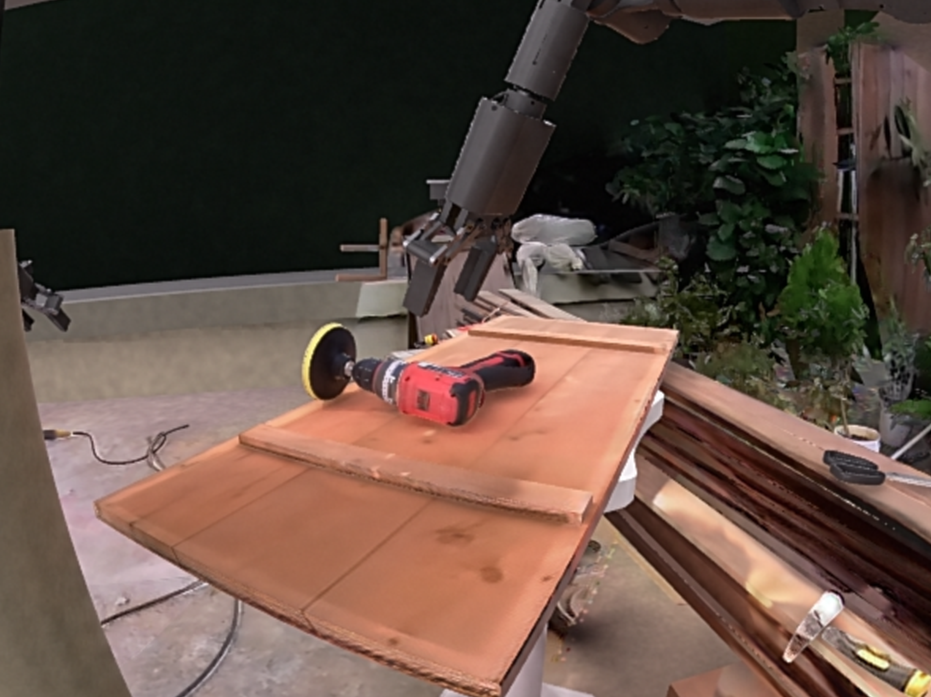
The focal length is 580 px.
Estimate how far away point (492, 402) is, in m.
0.68
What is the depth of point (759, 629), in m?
0.49
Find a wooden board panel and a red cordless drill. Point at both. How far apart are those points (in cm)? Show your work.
Wooden board panel: pixel (481, 555), depth ≈ 37.1 cm
Red cordless drill: pixel (324, 356), depth ≈ 65.0 cm
Difference across the image ≈ 21.1 cm
Depth difference = 65.0 − 37.1 = 27.9 cm
Straight-line distance = √(difference across the image² + depth difference²) = √(21.1² + 27.9²) = 35.0 cm
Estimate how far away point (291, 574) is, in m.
0.34
